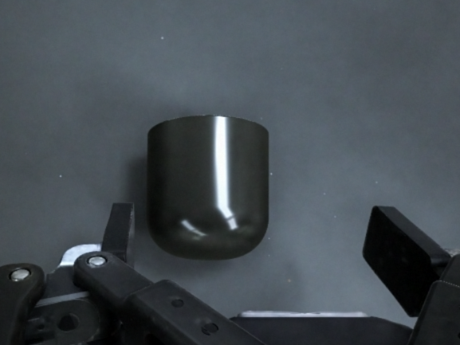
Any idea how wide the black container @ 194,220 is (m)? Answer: It's about 0.048 meters across.
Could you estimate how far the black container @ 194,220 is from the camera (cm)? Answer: Depth: 16.1 centimeters.
